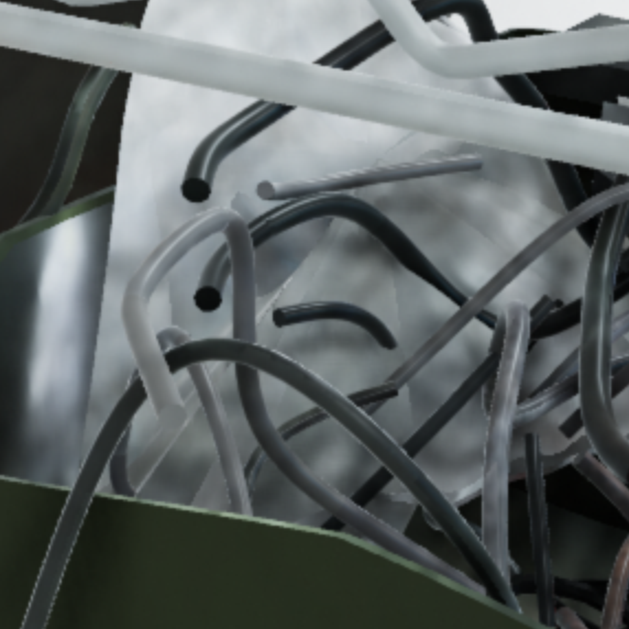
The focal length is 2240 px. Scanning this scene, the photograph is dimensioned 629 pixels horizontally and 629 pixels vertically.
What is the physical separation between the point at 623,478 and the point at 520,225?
11.3cm

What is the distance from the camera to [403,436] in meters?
0.457

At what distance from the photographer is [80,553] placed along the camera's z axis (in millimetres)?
350

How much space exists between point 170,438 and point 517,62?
153 mm

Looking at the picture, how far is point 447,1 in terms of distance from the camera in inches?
17.70

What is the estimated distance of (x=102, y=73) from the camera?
43.2cm

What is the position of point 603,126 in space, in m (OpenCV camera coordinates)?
(0.039, -0.026, 0.305)

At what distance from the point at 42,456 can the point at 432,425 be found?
7.3 cm

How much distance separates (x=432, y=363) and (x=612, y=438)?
0.056 meters

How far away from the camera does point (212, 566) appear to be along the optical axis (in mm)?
337

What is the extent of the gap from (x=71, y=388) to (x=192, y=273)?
3.7 cm

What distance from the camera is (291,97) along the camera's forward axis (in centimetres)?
32.0

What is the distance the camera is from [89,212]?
17.09 inches

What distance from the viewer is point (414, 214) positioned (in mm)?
490

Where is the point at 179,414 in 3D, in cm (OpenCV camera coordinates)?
(-1.9, 1.4, 31.0)

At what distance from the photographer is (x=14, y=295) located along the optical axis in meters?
0.406

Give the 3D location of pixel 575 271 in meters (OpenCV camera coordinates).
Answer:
(0.060, -0.010, 0.523)
